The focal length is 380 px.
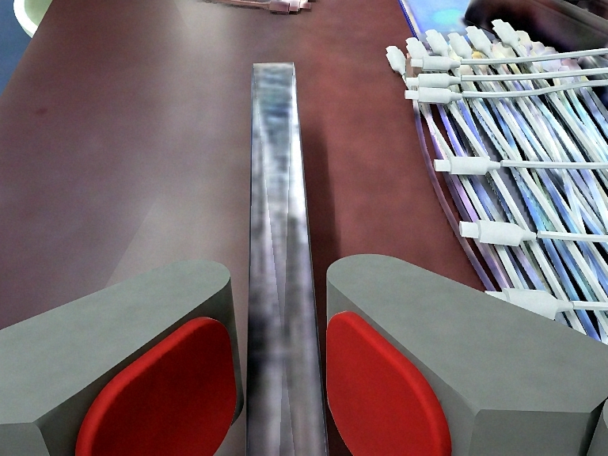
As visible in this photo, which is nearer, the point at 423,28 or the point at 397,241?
the point at 397,241

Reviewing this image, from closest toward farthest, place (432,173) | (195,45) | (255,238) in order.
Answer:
(255,238) < (432,173) < (195,45)

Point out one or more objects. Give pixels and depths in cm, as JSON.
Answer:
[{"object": "grey metal bar", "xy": [273, 300], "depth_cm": 10.0}, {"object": "white cable", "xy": [507, 229], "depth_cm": 13.2}]

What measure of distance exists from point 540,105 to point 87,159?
213mm

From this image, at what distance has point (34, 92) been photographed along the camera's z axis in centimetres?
20.1

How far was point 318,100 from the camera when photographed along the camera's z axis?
7.80 inches

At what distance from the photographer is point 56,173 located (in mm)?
170

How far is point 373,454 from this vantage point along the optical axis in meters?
0.067

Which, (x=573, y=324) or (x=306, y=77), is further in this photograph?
(x=306, y=77)

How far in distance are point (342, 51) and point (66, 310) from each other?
20.4cm

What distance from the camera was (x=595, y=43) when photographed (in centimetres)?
19.1

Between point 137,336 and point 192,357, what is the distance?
0.010 meters

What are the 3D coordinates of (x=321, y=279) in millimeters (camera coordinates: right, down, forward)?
(7, 19, 142)

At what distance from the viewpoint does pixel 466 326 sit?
6.1 cm

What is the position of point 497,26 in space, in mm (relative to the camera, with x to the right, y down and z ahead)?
(106, -110, 207)

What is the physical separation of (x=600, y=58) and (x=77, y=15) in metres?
0.303

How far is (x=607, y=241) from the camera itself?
12.9 centimetres

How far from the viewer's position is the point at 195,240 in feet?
0.496
